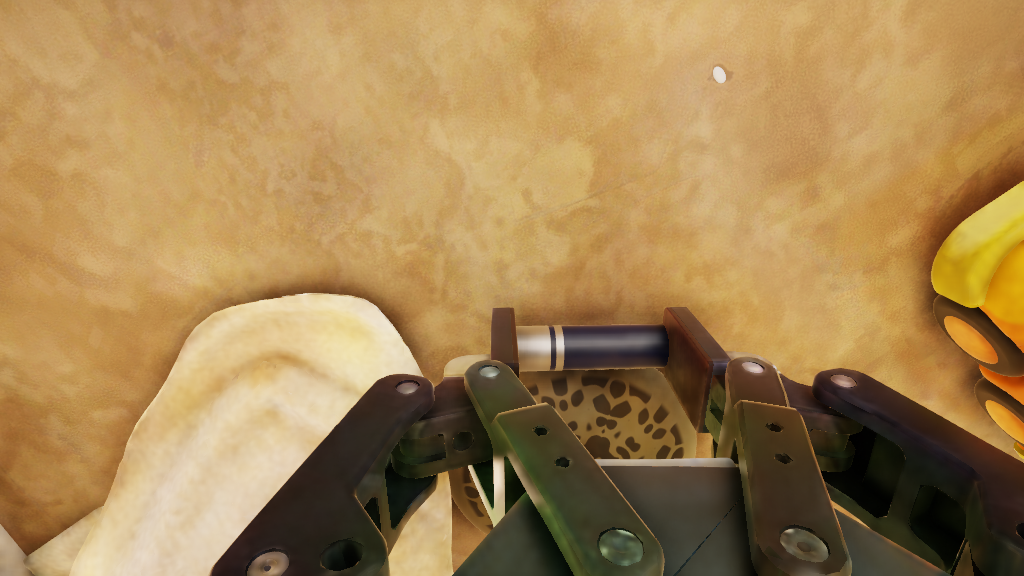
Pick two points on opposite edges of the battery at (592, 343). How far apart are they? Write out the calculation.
Actual size ~ 1.4 cm
Endpoints: (592, 325), (593, 369)
Size in pixels = sqrt((593 - 592)**2 + (369 - 325)**2) = 44 px
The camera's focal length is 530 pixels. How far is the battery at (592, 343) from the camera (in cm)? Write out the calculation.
Distance = focal length * actual size / size in pixels = 530 * 1.4 / 44 = 16.9 cm
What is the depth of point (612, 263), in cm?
17.6
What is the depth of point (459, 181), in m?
0.162
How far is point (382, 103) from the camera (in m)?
0.152
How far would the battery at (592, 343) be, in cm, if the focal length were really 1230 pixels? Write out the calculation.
Distance = focal length * actual size / size in pixels = 1230 * 1.4 / 44 = 39.1 cm
